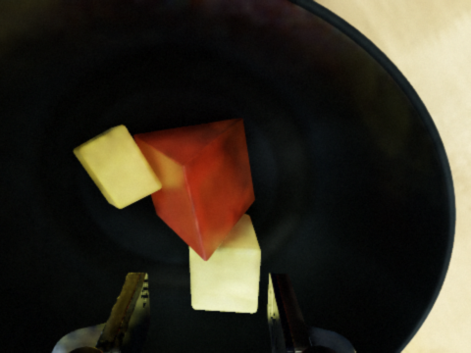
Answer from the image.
Question: Robot, is the yellow block @ [133, 178] under 20 mm from your finger tips?
Answer: no

Question: Robot, is the spot at pixel [100, 53] under 40 mm from your finger tips?
Answer: no

Question: Robot, is the spot at pixel [281, 73] under 41 mm from your finger tips?
Answer: no

Question: Robot, is the spot at pixel [188, 109] under 200 mm from your finger tips?
Answer: yes

